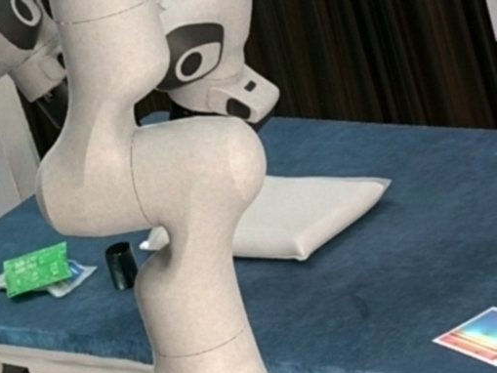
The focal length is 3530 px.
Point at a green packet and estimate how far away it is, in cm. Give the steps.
Location: (23, 269)
Opposite edges: (5, 280), (67, 259)
Size in the image = √((67 − 5)² + (280 − 259)²) = 65 px
Physical size ≈ 8.5 cm
Depth = focal length × physical size ÷ size in the image = 3530 × 8.5 ÷ 65 = 461.6 cm
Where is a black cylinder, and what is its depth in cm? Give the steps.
Location: (120, 261)
Opposite edges: (115, 243), (129, 287)
Size in the image = √((129 − 115)² + (287 − 243)²) = 46 px
Physical size ≈ 6.1 cm
Depth = focal length × physical size ÷ size in the image = 3530 × 6.1 ÷ 46 = 468.1 cm
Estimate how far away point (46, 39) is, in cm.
430.5
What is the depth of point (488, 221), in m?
4.327
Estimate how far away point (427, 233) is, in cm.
435.0
